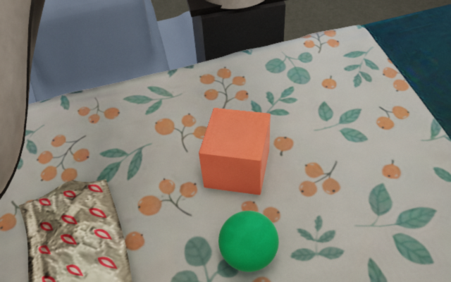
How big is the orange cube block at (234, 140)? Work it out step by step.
Physical span ≈ 9.6 cm
Endpoints: (228, 190), (239, 110)
Span in the image = √((239 - 228)² + (190 - 110)²) = 81 px
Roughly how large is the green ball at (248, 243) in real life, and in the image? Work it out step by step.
Physical span ≈ 6.1 cm
Endpoints: (248, 210), (248, 271)
Span in the image = 271 - 210 = 61 px
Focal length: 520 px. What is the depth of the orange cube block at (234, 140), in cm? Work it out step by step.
Depth = focal length × physical span / span in the image = 520 × 9.6 / 81 = 61.6 cm
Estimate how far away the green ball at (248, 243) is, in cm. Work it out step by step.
Depth = focal length × physical span / span in the image = 520 × 6.1 / 61 = 52.0 cm
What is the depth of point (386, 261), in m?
0.556
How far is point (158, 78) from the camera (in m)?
0.752
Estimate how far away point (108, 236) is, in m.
0.582
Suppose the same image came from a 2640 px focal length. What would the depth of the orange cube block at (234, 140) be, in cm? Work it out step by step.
Depth = focal length × physical span / span in the image = 2640 × 9.6 / 81 = 312.9 cm
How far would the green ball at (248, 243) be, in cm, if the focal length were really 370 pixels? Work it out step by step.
Depth = focal length × physical span / span in the image = 370 × 6.1 / 61 = 37.0 cm
